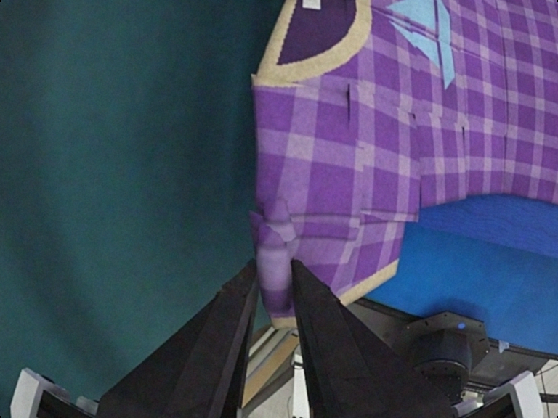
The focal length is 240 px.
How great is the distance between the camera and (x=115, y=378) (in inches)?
8.30

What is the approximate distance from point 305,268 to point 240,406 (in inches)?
2.32

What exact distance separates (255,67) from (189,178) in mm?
178

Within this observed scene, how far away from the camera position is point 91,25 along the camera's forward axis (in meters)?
0.11

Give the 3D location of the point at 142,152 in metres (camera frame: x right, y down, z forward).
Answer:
(-0.131, -0.054, 0.200)

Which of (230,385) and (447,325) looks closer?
(230,385)

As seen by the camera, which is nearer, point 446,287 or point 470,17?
point 470,17

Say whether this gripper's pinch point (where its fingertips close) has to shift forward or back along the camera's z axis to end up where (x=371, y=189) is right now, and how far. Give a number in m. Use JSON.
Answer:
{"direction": "forward", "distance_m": 0.037}

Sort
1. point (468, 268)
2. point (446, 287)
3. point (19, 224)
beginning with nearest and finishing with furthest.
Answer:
1. point (19, 224)
2. point (468, 268)
3. point (446, 287)

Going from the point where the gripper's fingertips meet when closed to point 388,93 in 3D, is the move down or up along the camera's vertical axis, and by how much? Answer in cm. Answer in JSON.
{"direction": "up", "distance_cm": 10.4}

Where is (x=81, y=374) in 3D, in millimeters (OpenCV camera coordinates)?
(-237, 199, 166)

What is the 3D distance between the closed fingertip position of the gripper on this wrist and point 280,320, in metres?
0.05

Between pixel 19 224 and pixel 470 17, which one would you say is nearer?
pixel 19 224

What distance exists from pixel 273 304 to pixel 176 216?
0.677ft

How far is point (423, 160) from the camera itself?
162 millimetres

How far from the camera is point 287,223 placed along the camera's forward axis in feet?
0.31

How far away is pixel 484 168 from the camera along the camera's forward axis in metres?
0.18

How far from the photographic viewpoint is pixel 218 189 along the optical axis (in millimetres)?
304

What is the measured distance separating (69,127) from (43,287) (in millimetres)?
143

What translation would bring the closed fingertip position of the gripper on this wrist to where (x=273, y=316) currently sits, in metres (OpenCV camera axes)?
(-0.001, 0.037, 0.021)

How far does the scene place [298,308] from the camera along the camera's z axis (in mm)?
83

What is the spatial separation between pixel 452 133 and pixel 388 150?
0.09 m

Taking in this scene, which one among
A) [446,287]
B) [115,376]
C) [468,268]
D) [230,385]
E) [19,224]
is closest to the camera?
[230,385]

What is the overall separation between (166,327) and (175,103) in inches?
11.34

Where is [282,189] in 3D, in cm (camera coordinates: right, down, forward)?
(0.2, -0.9, 11.0)

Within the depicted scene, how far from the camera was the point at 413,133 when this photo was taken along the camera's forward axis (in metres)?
0.16

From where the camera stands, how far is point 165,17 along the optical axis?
161 millimetres
